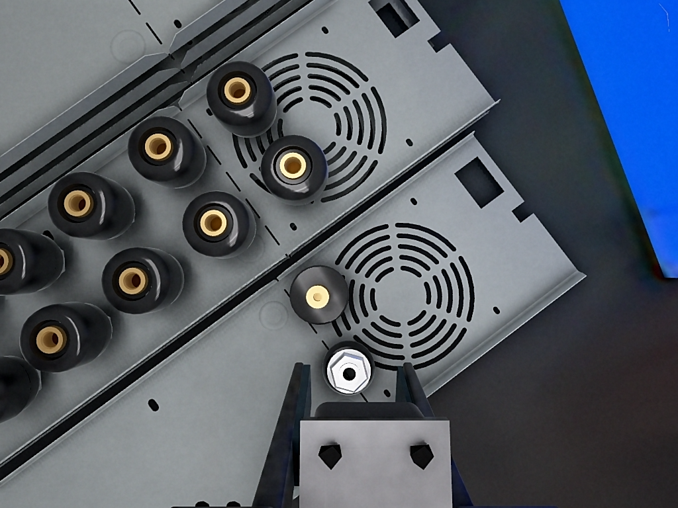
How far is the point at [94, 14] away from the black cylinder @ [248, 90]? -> ~88 millimetres
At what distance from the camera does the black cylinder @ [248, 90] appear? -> ~168 millimetres
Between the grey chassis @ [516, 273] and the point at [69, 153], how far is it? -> ~260 millimetres
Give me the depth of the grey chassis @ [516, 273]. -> ~210 millimetres
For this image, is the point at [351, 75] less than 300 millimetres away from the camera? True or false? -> True
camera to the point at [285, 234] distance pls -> ~197 millimetres
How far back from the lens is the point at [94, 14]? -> ~176 millimetres
